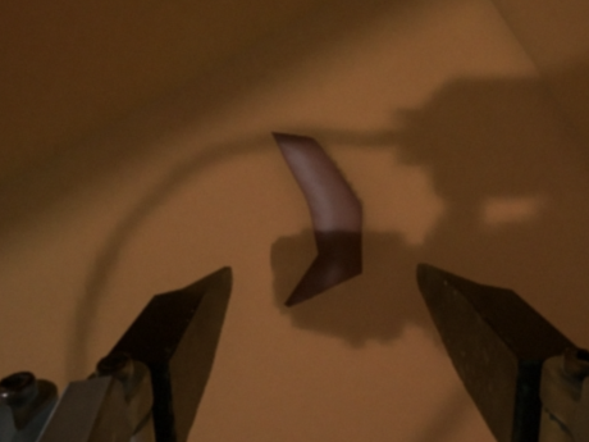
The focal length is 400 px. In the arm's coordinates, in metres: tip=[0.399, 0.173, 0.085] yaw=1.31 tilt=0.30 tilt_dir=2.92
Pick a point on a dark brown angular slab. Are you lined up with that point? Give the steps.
Dark brown angular slab: pixel (334, 214)
Spot straight below the gripper: (321, 265)
Error right in the picture ≈ 0.005 m
Error up in the picture ≈ 0.019 m
Picture right, in the arm's axes = (cos(yaw), sin(yaw)) = (cos(1.31), sin(1.31)) = (0.258, 0.966)
Picture up, in the arm's axes = (-sin(yaw), cos(yaw)) = (-0.966, 0.258)
Move = error right × picture right + error up × picture up = 0.005 × (0.258, 0.966) + 0.019 × (-0.966, 0.258) = (-0.017, 0.010) m
New position = tip + move = (0.399, 0.173) + (-0.017, 0.010) = (0.382, 0.183) m
Length of the move = √((-0.017)² + 0.010²) = 0.01972 m
Lined up (within 0.02 m)? 0.01972 < 0.02, so yes
